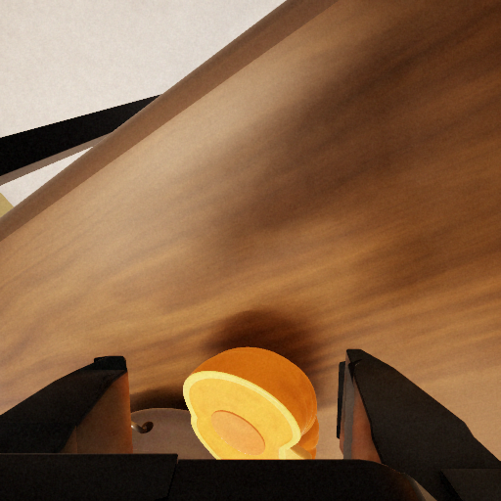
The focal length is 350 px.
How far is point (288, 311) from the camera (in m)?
0.124
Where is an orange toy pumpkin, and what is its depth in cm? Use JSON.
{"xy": [270, 402], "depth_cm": 10.3}
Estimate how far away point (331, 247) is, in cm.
10.9
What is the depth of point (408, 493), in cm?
1.6
